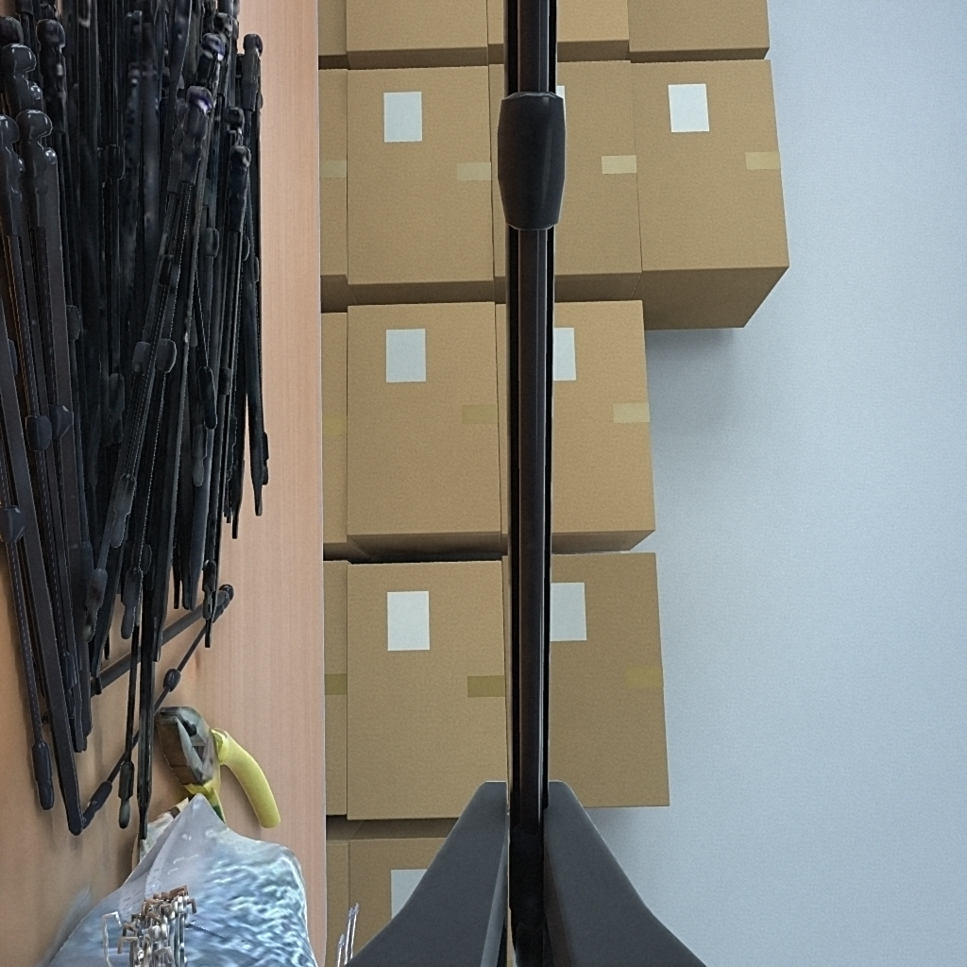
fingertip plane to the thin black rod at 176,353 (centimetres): 20
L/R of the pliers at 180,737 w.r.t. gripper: left
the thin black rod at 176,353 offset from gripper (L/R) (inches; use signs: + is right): -4
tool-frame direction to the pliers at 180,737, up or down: down
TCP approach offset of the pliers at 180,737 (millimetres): 215
